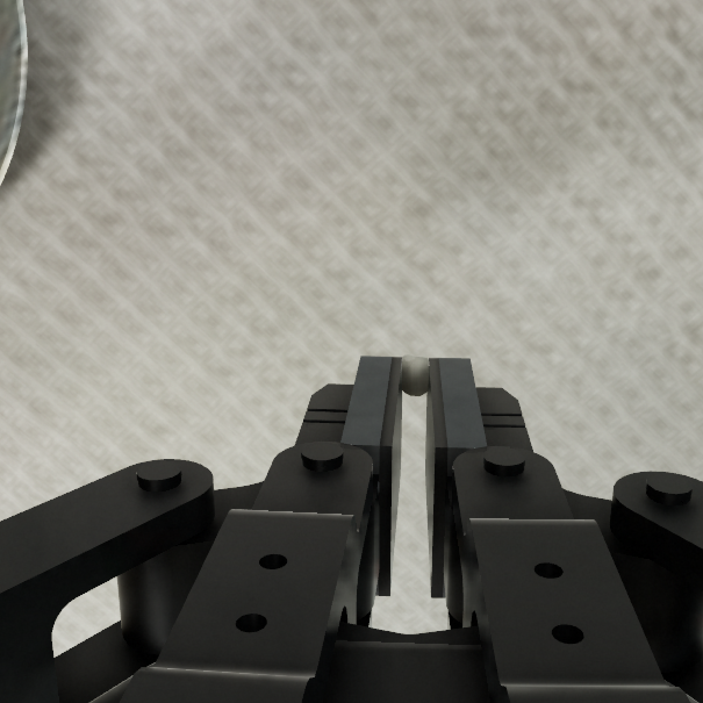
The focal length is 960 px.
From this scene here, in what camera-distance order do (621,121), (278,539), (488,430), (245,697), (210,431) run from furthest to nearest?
(210,431) → (621,121) → (488,430) → (278,539) → (245,697)

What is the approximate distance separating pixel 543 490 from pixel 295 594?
0.04 meters

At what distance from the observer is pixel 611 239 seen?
232 mm

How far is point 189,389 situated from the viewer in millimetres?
252

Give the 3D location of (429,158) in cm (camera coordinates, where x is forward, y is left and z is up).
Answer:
(22.8, -1.9, 4.6)

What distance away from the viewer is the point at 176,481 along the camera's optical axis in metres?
0.11

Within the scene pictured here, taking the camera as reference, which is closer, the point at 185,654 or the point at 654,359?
the point at 185,654

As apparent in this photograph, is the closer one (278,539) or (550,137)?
(278,539)

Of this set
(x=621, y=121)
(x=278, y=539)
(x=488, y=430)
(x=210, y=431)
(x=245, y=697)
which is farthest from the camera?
(x=210, y=431)

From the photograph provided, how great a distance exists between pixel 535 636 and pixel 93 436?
0.662 feet

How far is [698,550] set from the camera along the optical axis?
0.316 feet

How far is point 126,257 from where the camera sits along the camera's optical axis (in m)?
0.24

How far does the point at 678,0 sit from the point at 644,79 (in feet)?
0.06

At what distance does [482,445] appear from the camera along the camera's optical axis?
12.1cm

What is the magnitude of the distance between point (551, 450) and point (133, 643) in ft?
0.53

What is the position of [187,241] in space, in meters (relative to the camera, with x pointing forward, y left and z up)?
(0.239, 0.041, 0.027)

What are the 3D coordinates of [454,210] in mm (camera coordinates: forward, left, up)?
(232, -25, 34)

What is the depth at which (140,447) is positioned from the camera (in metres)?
0.26

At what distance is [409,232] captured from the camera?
0.23 m

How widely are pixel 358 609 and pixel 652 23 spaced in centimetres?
15.9

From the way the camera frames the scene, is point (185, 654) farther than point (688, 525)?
No

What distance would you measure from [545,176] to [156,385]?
0.369 ft

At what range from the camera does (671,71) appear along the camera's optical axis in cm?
21.8
